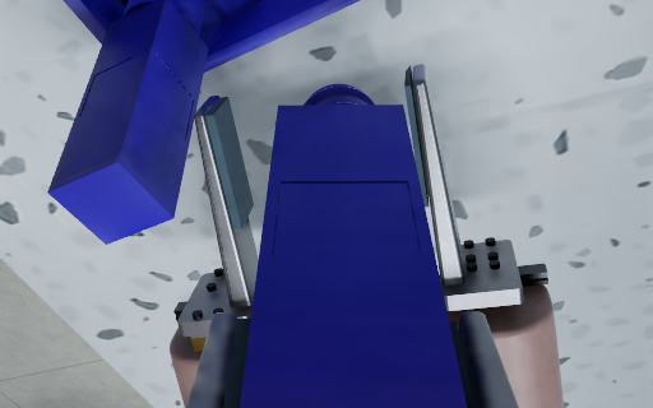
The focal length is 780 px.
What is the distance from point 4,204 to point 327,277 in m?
0.377

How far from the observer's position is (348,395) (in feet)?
0.339

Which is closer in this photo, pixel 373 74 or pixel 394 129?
pixel 394 129

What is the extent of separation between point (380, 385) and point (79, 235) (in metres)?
0.399

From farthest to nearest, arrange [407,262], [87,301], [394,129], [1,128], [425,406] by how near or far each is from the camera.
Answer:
[87,301], [1,128], [394,129], [407,262], [425,406]

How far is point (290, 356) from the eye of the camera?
0.110 meters

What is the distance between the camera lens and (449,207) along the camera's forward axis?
0.260 meters

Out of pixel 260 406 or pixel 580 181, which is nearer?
pixel 260 406

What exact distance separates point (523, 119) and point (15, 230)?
303mm

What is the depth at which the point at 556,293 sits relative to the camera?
19.97 inches

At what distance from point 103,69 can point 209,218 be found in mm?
172

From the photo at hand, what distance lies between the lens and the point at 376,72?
1.253ft

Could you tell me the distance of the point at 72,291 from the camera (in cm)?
51.2

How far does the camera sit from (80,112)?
0.934ft

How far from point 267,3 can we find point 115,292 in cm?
25.1

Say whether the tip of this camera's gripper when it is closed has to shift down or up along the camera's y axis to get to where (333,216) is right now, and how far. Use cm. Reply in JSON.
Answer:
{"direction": "up", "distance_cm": 2.5}

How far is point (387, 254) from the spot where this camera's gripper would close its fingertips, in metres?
0.020

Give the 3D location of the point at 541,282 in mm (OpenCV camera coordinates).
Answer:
(79, 29, 287)

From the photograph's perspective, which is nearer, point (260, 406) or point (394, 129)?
point (260, 406)

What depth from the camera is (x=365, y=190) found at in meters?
0.151

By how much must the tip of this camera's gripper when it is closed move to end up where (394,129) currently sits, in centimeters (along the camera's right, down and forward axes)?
(1.2, -4.4, 4.4)

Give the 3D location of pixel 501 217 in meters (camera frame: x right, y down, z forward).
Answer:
(0.103, 0.008, 0.456)

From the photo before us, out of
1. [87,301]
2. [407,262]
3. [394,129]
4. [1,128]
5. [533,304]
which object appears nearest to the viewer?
[407,262]

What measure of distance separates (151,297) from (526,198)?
0.250 meters

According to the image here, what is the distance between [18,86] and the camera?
39.1cm

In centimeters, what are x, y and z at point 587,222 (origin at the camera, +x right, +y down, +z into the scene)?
(15.4, 1.1, 45.8)

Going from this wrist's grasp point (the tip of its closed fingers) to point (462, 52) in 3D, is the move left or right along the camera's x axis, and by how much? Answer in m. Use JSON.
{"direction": "right", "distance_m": 0.062}
